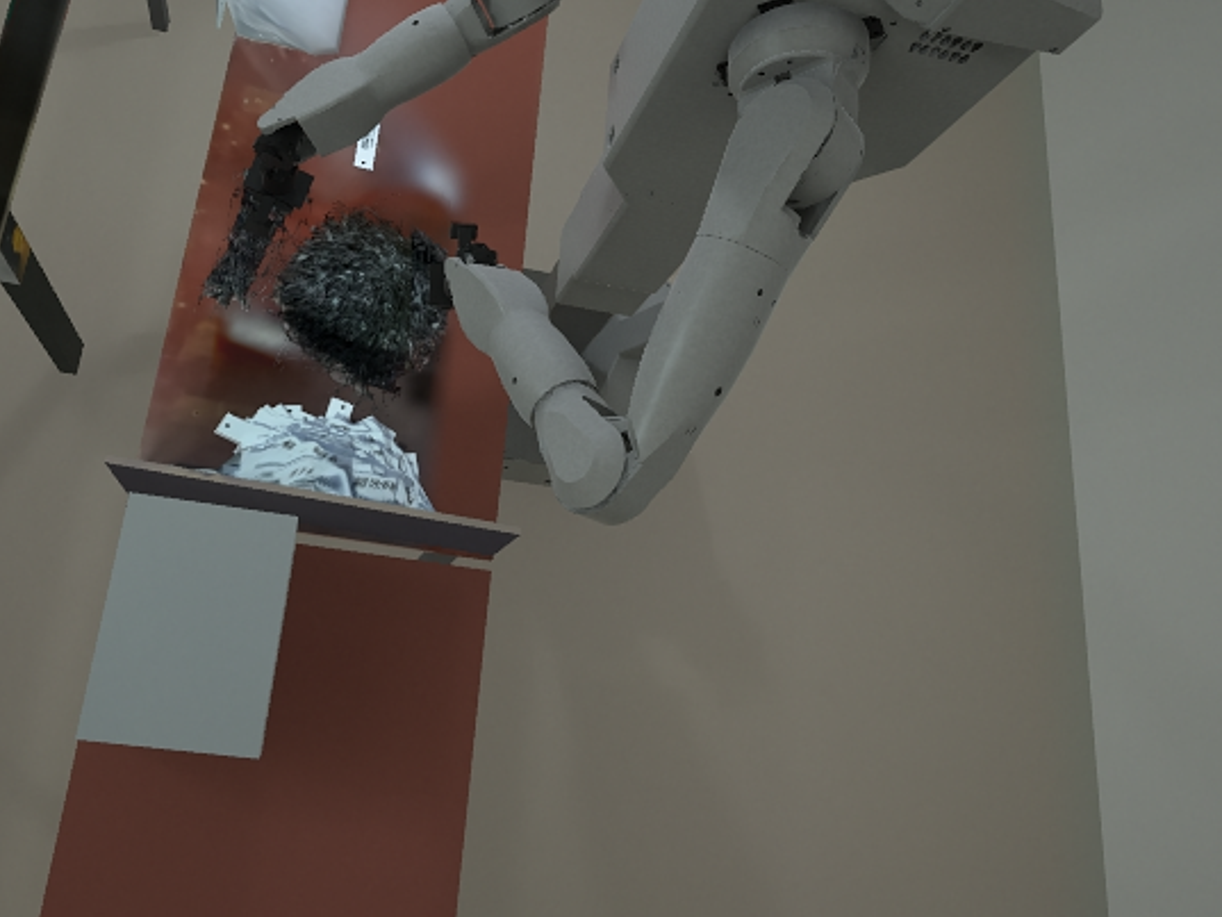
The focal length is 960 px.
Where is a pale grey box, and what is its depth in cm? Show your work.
Location: (192, 583)
Edges: (168, 748), (208, 503)
Apparent size = √((208 − 168)² + (748 − 503)²) = 248 px
Physical size ≈ 32.4 cm
Depth = focal length × physical size / apparent size = 960 × 32.4 / 248 = 125.4 cm
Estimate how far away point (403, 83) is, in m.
1.446
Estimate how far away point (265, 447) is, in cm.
157.7
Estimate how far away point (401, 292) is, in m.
1.700
